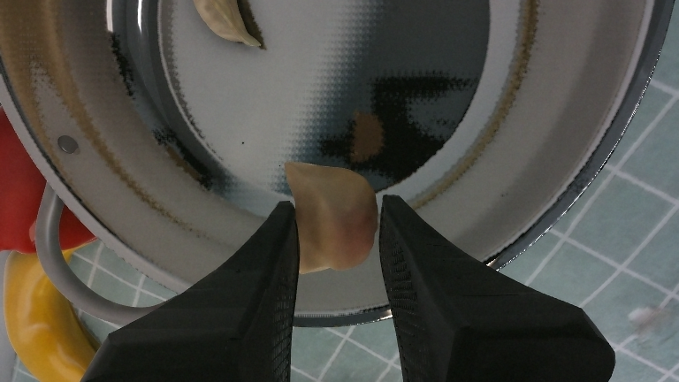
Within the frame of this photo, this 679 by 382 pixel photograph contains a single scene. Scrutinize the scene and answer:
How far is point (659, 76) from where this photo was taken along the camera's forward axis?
0.187 m

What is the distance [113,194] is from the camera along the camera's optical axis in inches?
7.37

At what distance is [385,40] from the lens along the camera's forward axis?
198 mm

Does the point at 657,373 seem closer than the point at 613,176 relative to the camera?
No

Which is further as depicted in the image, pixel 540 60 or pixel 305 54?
pixel 305 54

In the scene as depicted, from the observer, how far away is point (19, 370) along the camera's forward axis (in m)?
0.310

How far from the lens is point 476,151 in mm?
198

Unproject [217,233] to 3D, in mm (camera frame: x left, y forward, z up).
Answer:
(73, 211, -25)

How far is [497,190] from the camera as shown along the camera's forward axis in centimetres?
17.7

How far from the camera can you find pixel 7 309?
24.6 centimetres

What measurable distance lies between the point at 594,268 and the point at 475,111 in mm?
123

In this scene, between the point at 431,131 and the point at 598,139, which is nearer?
the point at 598,139

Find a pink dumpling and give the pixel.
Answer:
(337, 205)

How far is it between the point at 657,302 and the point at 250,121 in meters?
0.280

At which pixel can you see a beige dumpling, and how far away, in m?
(229, 19), 0.184 m

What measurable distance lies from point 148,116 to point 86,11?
0.061 m

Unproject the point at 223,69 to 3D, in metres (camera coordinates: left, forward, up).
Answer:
(0.071, 0.214, 0.074)

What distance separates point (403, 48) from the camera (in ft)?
0.650

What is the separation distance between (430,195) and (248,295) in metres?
0.161
